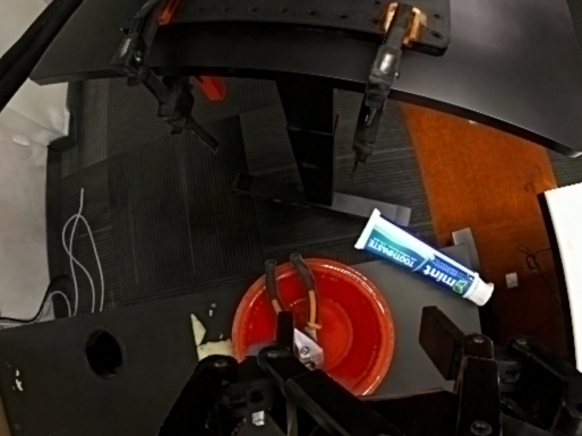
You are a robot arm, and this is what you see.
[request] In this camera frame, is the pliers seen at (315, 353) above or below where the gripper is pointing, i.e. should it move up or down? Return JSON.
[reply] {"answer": "down"}
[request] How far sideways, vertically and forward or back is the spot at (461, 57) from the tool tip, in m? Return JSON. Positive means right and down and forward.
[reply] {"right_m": 0.108, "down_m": -0.180, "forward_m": 0.103}
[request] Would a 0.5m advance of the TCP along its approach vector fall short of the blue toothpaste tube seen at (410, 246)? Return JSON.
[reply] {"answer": false}
